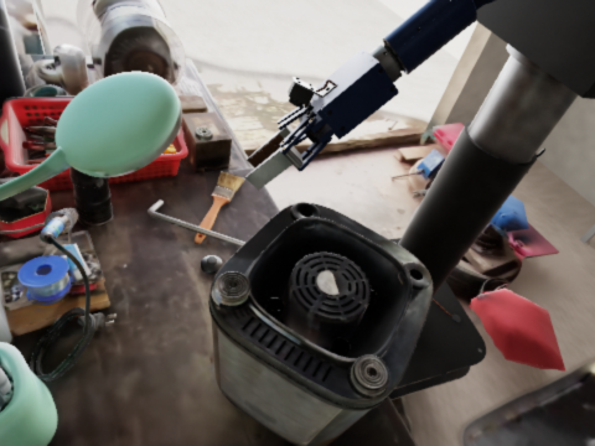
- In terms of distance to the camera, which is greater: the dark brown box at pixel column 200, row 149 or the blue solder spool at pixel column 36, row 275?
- The farther one is the dark brown box.
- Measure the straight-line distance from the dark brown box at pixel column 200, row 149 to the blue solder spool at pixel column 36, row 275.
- Roughly 37.0 cm.
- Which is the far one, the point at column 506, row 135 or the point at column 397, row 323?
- The farther one is the point at column 506, row 135.
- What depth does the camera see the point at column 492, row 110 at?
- 72.4 cm from the camera.
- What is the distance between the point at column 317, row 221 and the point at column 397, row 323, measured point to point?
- They're about 15.6 cm apart.
